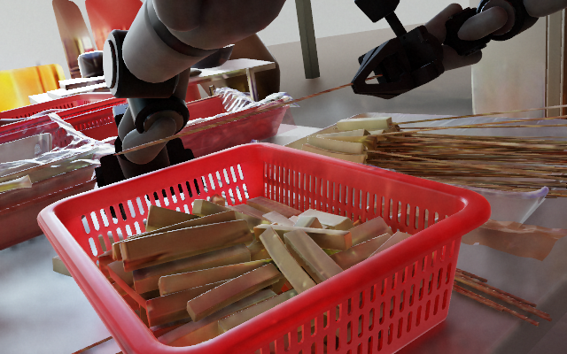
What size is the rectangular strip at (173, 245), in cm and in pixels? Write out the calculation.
Physical size: about 10.0 cm
Edges: (122, 257), (249, 229)
Size in pixels = sqrt((249 - 122)^2 + (257 - 229)^2) = 130 px
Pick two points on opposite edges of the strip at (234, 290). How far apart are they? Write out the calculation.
Physical size: about 7.3 cm
Edges: (188, 313), (277, 269)
Size in pixels = sqrt((277 - 188)^2 + (313 - 269)^2) = 99 px
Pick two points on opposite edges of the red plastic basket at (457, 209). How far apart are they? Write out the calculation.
Physical size: about 31.3 cm
Edges: (53, 248), (459, 248)
Size in pixels = 459 - 53 = 406 px
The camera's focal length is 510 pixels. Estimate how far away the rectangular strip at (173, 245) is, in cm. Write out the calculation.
Depth = focal length * physical size / size in pixels = 510 * 10.0 / 130 = 39.2 cm
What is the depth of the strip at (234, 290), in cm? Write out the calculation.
Depth = focal length * physical size / size in pixels = 510 * 7.3 / 99 = 37.6 cm
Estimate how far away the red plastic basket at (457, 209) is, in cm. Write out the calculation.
Depth = focal length * physical size / size in pixels = 510 * 31.3 / 406 = 39.3 cm
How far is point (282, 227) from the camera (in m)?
0.424
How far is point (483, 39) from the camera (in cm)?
66.5
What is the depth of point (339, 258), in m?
0.385
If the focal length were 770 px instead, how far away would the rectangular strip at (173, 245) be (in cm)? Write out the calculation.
Depth = focal length * physical size / size in pixels = 770 * 10.0 / 130 = 59.2 cm
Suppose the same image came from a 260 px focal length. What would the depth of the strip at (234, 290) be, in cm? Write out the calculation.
Depth = focal length * physical size / size in pixels = 260 * 7.3 / 99 = 19.2 cm
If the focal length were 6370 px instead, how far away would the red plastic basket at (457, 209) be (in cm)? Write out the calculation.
Depth = focal length * physical size / size in pixels = 6370 * 31.3 / 406 = 491.1 cm
